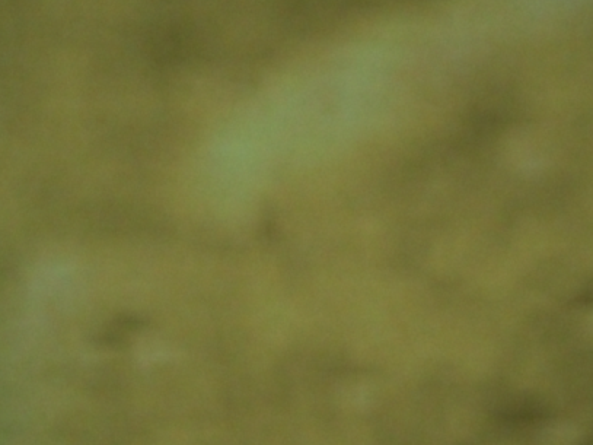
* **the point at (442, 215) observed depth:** 2 in.
